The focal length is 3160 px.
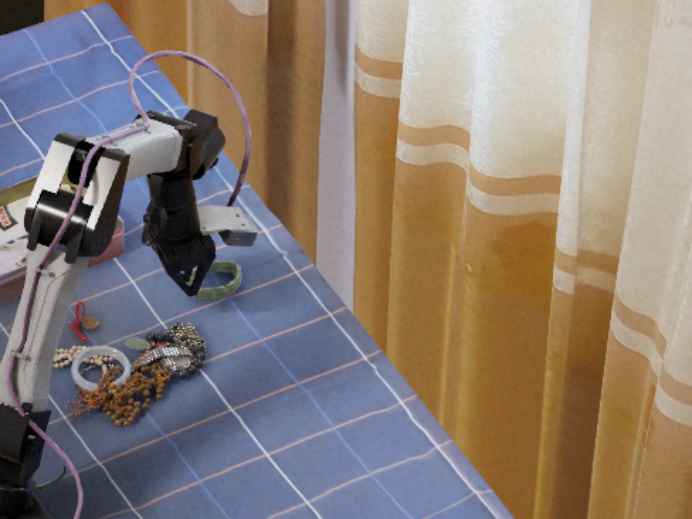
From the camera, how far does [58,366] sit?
4047 mm

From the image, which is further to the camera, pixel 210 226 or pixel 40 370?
pixel 210 226

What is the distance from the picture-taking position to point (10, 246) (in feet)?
13.84

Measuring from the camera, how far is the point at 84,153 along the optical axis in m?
3.71

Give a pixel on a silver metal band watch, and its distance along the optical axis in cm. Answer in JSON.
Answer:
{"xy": [182, 360], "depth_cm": 405.3}

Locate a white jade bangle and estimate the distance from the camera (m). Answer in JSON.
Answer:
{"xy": [77, 362], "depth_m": 4.027}

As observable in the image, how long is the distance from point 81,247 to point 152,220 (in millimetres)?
311

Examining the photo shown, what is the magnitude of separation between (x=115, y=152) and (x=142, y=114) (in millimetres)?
187

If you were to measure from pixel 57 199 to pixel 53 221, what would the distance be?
2.8cm

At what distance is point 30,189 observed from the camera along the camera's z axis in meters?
4.26

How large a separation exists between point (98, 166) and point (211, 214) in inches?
14.65

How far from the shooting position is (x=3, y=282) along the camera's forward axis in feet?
13.51

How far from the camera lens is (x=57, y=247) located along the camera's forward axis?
3.73 m

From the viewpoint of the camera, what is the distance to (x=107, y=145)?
3.74 meters

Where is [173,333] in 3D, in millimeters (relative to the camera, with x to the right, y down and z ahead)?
(-223, 96, 4080)

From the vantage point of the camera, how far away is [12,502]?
12.358 feet

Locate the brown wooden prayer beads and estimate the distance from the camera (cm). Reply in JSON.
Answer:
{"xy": [148, 383], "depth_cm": 400.8}

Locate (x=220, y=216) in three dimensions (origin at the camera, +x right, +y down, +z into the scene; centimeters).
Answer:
(-16.1, -5.5, 404.7)

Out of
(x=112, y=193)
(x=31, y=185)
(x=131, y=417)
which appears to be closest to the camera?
(x=112, y=193)

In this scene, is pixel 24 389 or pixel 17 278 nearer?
pixel 24 389

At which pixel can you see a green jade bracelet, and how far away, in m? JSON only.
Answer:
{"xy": [209, 292], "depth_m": 4.140}
